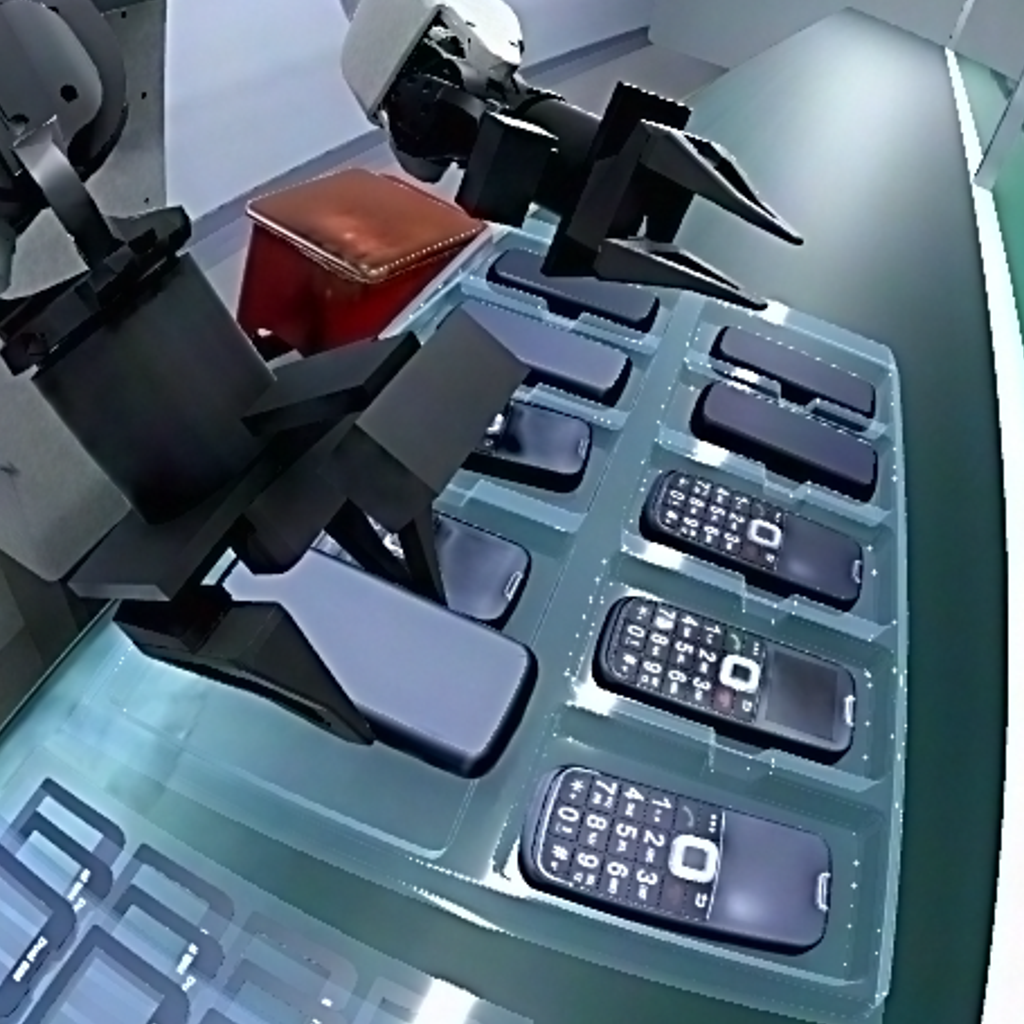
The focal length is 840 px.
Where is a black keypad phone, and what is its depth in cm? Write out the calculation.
Position in the image: (721, 692)
Edge pixels: (598, 637), (855, 723)
Apparent size = sqrt((855 - 598)^2 + (723 - 637)^2) = 271 px
Real size: about 12.0 cm
Depth = focal length * real size / apparent size = 840 * 12.0 / 271 = 37.2 cm
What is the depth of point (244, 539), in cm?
20.8
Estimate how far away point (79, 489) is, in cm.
52.7
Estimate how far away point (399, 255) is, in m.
1.093
